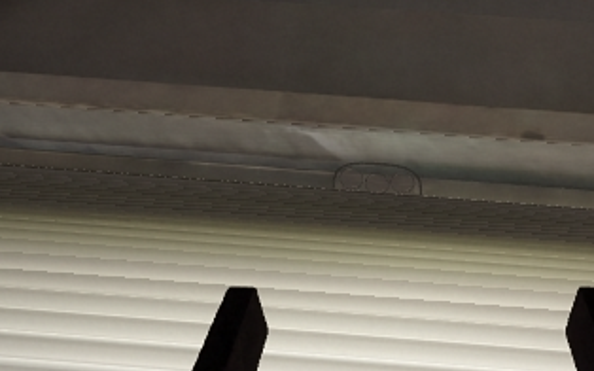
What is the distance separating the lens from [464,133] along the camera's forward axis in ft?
0.78

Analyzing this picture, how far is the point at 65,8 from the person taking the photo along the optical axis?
0.44 meters

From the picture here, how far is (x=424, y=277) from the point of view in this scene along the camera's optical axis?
241 mm

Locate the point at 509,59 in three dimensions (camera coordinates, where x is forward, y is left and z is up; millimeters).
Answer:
(309, -174, 102)

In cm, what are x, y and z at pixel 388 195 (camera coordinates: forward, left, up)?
(26.2, -6.0, -0.5)

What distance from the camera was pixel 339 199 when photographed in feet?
0.88

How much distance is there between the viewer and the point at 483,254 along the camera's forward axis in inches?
9.15

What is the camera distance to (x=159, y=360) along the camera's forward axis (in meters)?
0.26

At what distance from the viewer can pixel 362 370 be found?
223 mm

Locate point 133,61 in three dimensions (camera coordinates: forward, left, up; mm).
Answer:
(386, 121, 104)

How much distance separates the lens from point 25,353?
279 millimetres

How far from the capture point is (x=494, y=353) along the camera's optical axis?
0.686ft

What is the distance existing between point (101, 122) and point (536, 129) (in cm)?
27.4
